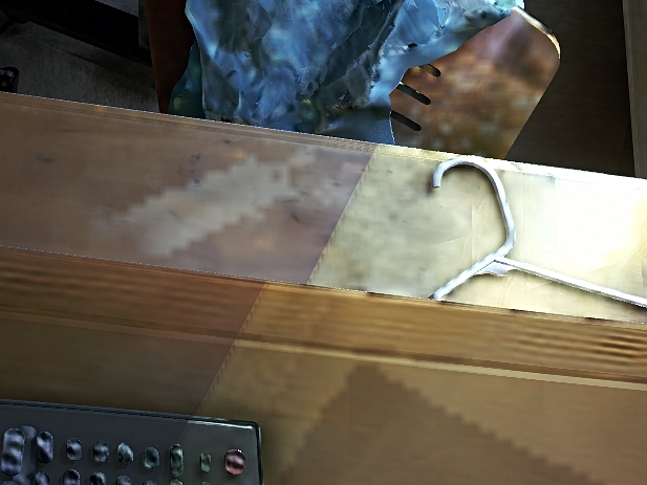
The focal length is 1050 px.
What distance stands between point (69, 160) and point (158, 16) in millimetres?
214

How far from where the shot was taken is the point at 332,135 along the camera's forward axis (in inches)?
41.10

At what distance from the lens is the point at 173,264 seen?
868 millimetres

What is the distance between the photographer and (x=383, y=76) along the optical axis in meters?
0.98

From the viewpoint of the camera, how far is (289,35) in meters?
0.98

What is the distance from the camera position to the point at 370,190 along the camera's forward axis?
928 mm

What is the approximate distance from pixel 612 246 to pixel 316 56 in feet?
1.07

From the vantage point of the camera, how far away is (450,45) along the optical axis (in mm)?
992

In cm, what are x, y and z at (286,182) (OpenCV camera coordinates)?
(-3.2, -5.2, 91.8)

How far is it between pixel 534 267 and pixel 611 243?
85mm

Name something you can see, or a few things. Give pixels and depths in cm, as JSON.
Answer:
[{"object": "white clothes hanger", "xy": [483, 265], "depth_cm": 90.7}]

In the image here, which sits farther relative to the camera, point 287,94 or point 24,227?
point 287,94

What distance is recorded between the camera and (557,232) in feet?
3.09

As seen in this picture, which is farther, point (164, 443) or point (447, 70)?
point (447, 70)

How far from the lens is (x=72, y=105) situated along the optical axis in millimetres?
917

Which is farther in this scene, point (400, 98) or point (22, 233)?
point (400, 98)

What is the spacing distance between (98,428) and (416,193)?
1.968 feet

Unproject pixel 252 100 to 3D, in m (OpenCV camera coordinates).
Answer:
(-0.068, -0.137, 1.002)
